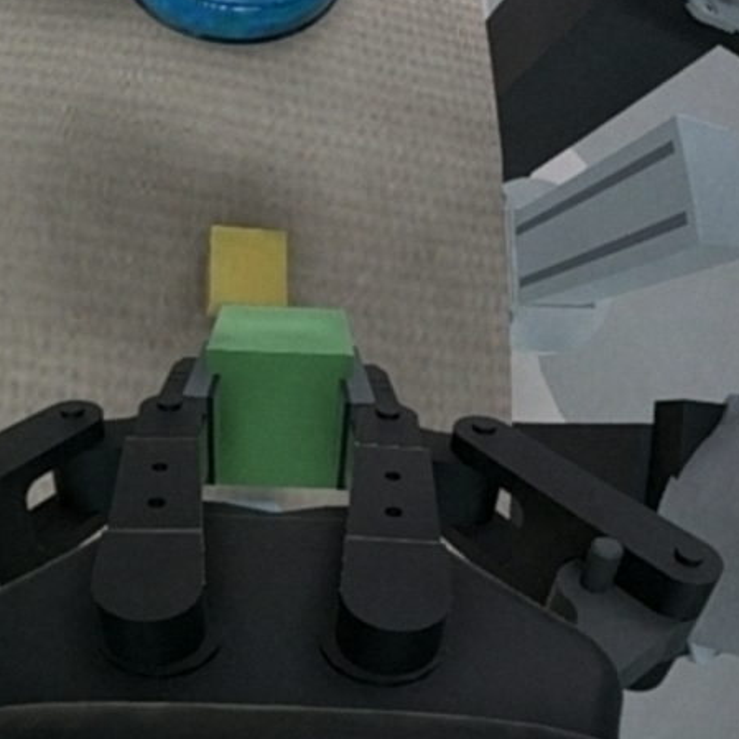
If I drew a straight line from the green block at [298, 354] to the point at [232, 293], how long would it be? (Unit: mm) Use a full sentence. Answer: The actual distance between the green block at [298, 354] and the point at [232, 293] is close to 132 mm.
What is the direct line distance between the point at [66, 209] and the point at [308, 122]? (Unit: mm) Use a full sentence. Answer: The distance from the point at [66, 209] to the point at [308, 122] is 138 mm.
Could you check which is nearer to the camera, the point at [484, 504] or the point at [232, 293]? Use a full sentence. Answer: Out of the point at [484, 504] and the point at [232, 293], closest to the camera is the point at [484, 504].
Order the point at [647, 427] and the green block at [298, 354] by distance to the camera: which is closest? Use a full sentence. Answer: Of the two, the point at [647, 427] and the green block at [298, 354], the one nearest the camera is the green block at [298, 354].
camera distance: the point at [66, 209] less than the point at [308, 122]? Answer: Yes
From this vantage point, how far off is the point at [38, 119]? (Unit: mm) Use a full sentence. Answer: Measured from the camera, the point at [38, 119] is 259 mm away.
